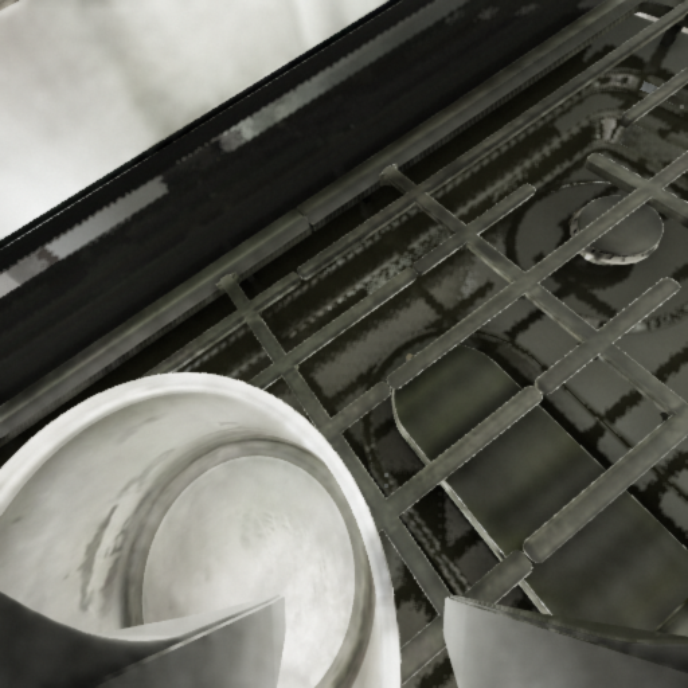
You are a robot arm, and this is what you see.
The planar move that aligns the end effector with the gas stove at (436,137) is 6.7 cm right and 19.8 cm up.
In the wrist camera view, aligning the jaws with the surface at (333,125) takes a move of 1.3 cm left and 20.2 cm up.
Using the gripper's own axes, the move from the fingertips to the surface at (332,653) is 1.0 cm left, 7.5 cm down and 4.9 cm forward.
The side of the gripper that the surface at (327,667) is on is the left.
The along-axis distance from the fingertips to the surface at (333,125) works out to 20.5 cm.
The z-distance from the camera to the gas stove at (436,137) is 27.1 cm.
